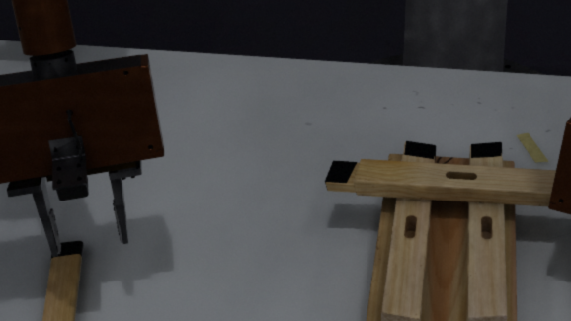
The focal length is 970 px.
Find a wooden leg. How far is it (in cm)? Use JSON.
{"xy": [400, 299], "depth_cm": 84.7}
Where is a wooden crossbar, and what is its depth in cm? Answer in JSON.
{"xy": [59, 290], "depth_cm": 90.7}
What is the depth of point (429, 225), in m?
0.937
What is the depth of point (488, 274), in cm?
87.0
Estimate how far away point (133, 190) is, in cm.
103.1
